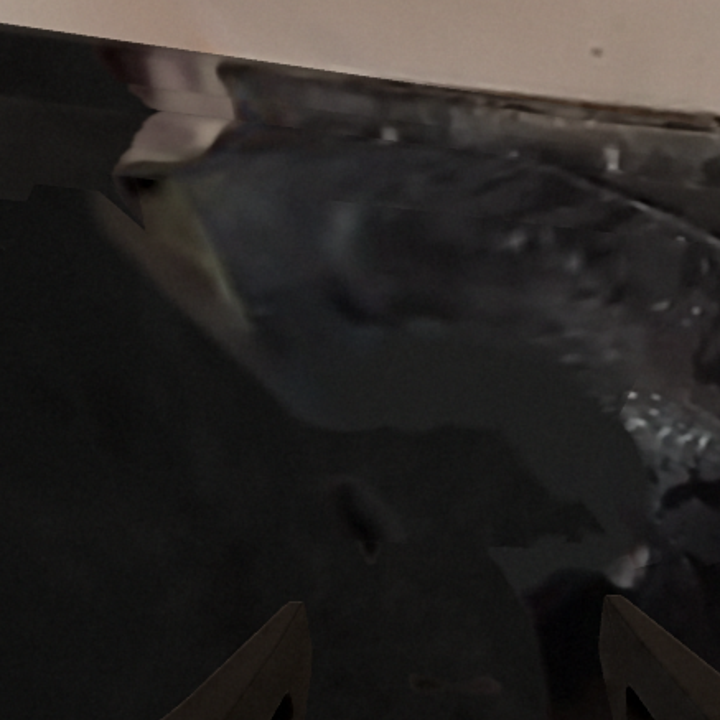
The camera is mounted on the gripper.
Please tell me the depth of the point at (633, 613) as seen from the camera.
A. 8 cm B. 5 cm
A
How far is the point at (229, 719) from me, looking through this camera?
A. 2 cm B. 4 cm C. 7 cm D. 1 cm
C
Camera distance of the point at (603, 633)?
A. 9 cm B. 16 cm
A
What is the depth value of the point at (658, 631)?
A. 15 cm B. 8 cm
B
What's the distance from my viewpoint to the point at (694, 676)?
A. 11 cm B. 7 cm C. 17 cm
B
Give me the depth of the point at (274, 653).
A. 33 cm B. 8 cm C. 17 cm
B
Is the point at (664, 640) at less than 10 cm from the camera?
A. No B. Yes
B
